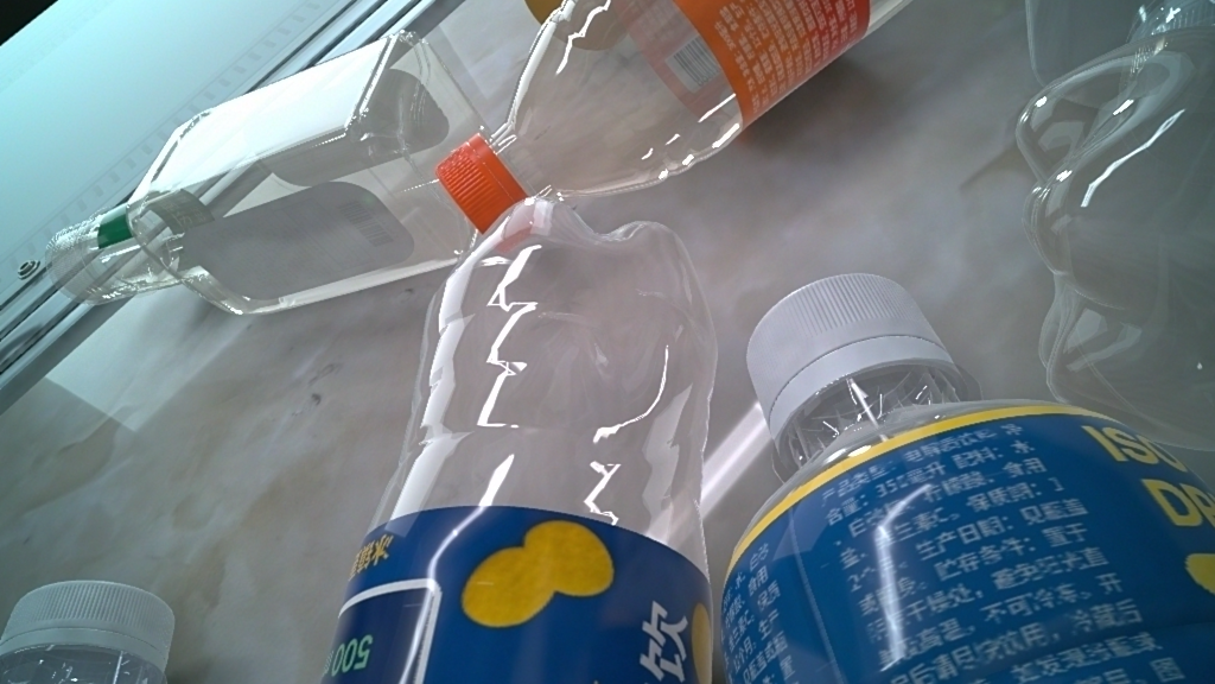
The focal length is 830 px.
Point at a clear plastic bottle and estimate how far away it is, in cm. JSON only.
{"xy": [323, 188], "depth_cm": 22.5}
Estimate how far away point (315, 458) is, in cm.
22.9
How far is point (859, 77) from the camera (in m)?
0.227
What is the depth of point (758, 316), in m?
0.192
